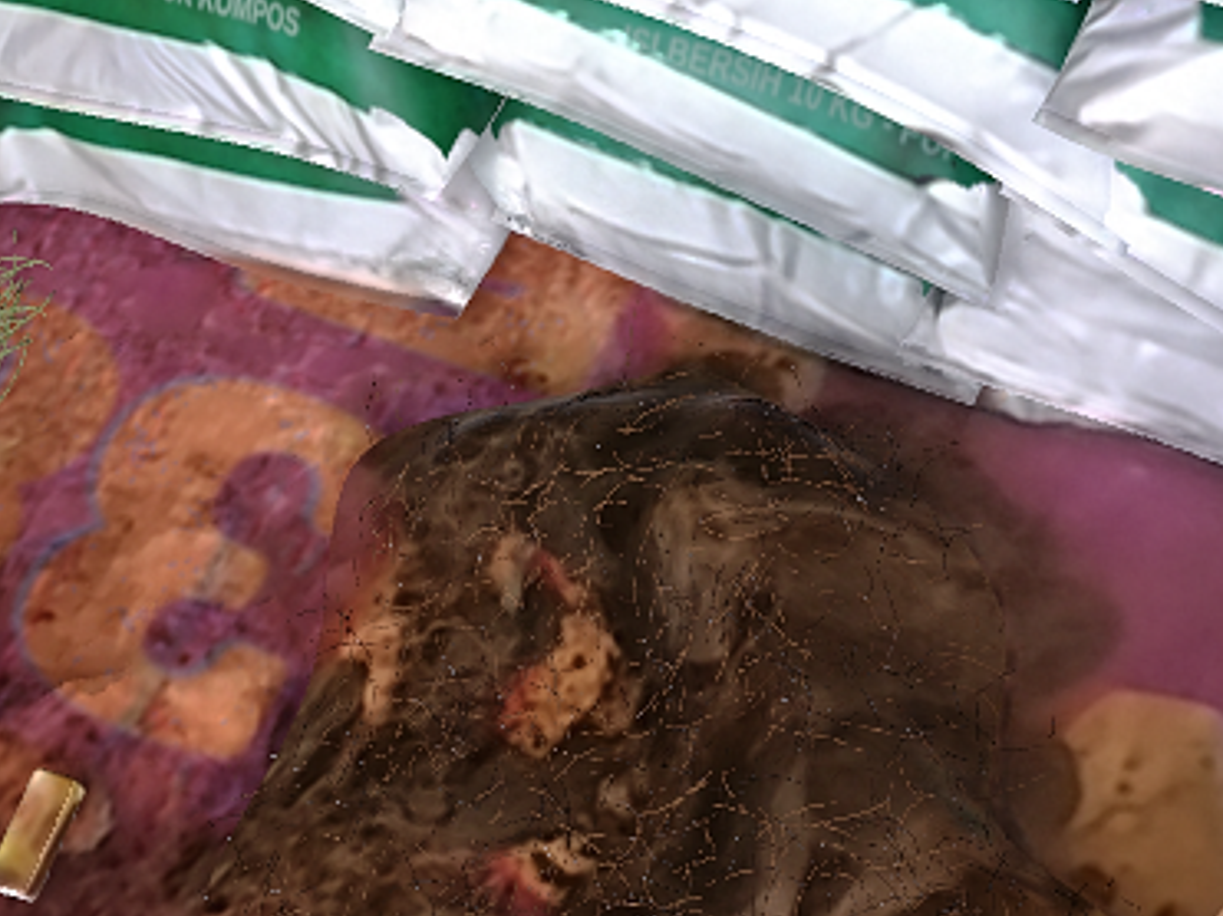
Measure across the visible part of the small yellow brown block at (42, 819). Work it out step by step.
Physical size: about 5.4 cm
Edge pixels: (9, 892), (63, 774)
Apparent size = sqrt((63 - 9)^2 + (892 - 774)^2) = 130 px
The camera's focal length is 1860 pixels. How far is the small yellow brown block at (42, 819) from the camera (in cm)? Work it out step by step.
Distance = focal length * physical size / apparent size = 1860 * 5.4 / 130 = 77.3 cm
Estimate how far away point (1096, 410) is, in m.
0.79
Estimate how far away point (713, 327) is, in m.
0.89
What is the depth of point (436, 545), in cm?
84.4
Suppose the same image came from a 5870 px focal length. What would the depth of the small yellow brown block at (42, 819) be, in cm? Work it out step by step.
Distance = focal length * physical size / apparent size = 5870 * 5.4 / 130 = 243.8 cm
